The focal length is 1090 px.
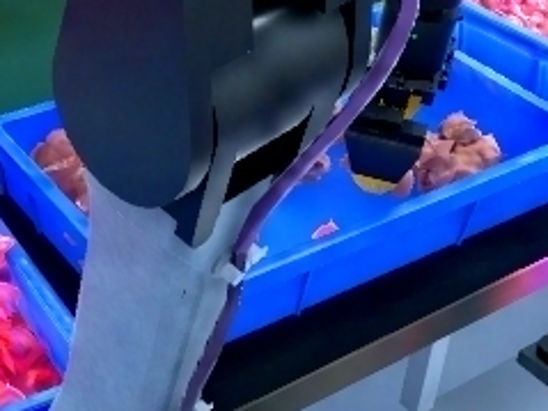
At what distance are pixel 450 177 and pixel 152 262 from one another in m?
0.580

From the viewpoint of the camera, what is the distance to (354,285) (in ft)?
2.832

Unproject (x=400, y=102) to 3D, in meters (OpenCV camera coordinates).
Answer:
(0.094, -0.078, 0.847)

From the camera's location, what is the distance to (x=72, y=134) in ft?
1.185

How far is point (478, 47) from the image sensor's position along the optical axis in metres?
1.137

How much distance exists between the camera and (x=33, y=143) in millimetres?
922

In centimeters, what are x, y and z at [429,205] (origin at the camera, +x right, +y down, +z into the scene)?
(11.7, 0.1, 84.4)

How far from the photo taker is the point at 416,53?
0.848 metres

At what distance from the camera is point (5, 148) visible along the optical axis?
86.4 cm

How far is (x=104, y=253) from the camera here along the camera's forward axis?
0.416 metres

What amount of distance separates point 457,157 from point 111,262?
576 millimetres

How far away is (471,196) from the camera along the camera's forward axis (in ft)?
2.858

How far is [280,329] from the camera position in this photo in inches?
32.29

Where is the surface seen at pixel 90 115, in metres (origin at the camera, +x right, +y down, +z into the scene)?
(-0.059, -0.029, 0.350)
